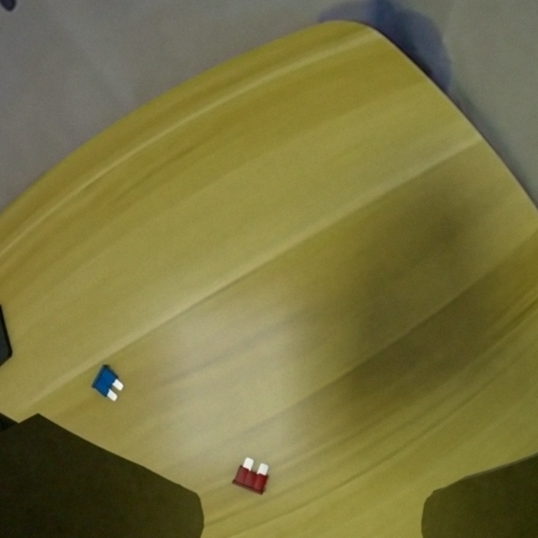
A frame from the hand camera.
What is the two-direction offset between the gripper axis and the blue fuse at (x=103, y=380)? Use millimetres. left: 139 millimeters; down: 28 millimeters
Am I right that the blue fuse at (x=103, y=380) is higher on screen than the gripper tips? yes
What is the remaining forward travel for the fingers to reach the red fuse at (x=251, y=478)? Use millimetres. 110 millimeters
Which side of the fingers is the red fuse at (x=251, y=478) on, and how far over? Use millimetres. left: 37 millimeters
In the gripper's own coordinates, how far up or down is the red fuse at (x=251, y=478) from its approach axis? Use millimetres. down: 77 millimeters
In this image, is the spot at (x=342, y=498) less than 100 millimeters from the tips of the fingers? no
